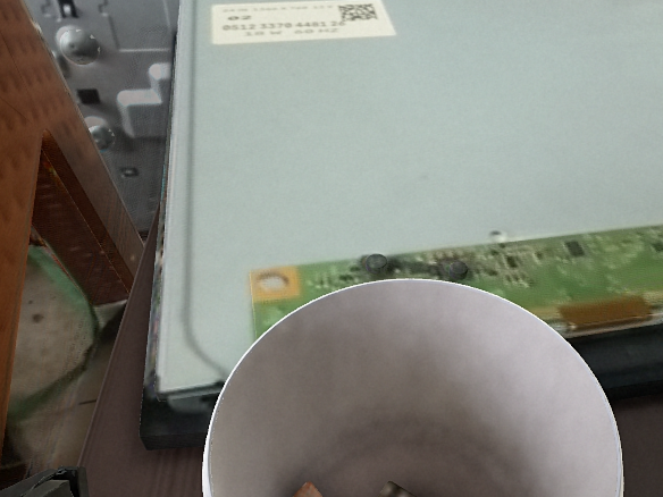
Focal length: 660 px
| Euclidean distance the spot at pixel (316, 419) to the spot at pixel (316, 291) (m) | 0.05 |
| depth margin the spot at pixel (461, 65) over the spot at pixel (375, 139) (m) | 0.04 |
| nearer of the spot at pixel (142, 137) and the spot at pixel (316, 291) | spot at pixel (316, 291) |
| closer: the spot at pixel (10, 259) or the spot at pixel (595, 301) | spot at pixel (595, 301) |
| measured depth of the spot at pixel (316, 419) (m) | 0.17 |
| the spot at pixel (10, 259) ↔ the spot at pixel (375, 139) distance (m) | 0.20 |
